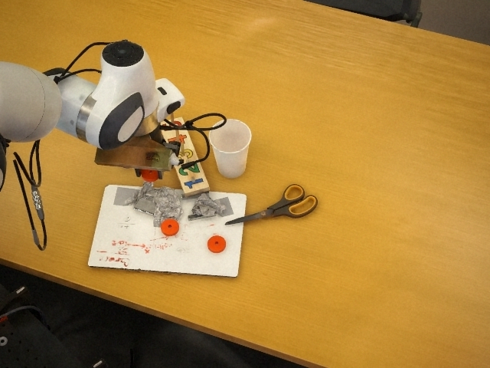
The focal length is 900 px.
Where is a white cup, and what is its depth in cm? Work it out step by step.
Location: (224, 148)
Edge pixels: (214, 154), (249, 142)
Apparent size = sqrt((249 - 214)**2 + (154 - 142)**2) = 37 px
Real size ~ 8.0 cm
Depth = focal length * real size / apparent size = 900 * 8.0 / 37 = 194.6 cm
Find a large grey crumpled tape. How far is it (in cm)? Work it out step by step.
Location: (168, 204)
Edge pixels: (140, 190), (179, 217)
Apparent size = sqrt((179 - 140)**2 + (217 - 190)**2) = 47 px
Real size ~ 10.2 cm
Depth = focal length * real size / apparent size = 900 * 10.2 / 47 = 195.3 cm
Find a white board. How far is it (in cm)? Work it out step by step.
Location: (115, 243)
Edge pixels: (96, 225), (241, 236)
Apparent size = sqrt((241 - 96)**2 + (236 - 225)**2) = 145 px
Real size ~ 29.9 cm
Depth = focal length * real size / apparent size = 900 * 29.9 / 145 = 185.6 cm
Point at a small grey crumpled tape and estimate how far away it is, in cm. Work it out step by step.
Location: (202, 208)
Edge pixels: (194, 201), (217, 212)
Apparent size = sqrt((217 - 194)**2 + (212 - 201)**2) = 25 px
Real size ~ 5.3 cm
Depth = focal length * real size / apparent size = 900 * 5.3 / 25 = 190.8 cm
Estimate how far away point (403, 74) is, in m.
2.078
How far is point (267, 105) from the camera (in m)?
2.032
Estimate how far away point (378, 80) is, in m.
2.070
